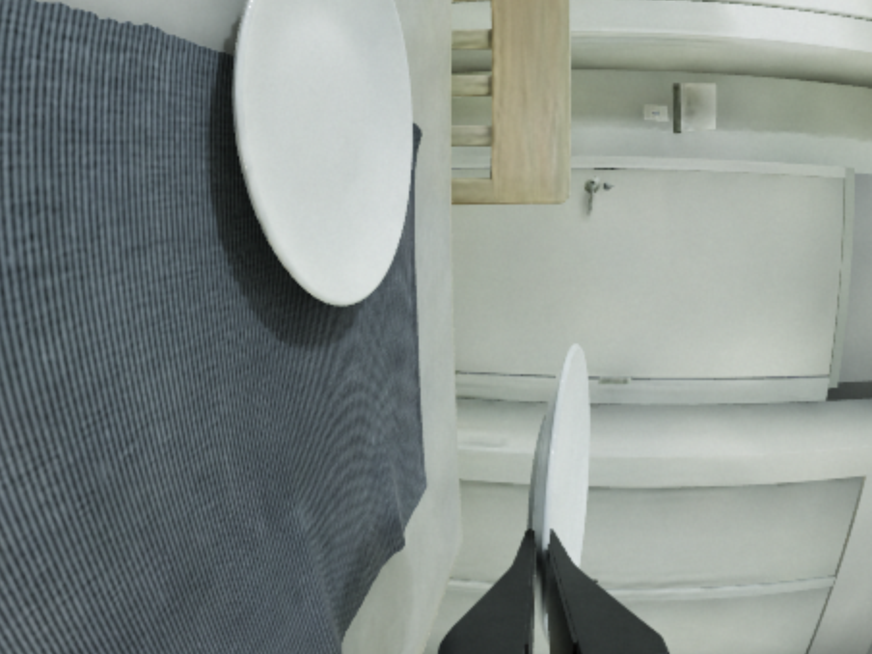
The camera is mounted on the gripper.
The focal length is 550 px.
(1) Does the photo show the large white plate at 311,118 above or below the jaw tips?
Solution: above
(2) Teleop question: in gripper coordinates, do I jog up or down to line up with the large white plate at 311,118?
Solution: up
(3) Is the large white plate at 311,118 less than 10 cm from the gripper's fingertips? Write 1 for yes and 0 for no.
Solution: 0
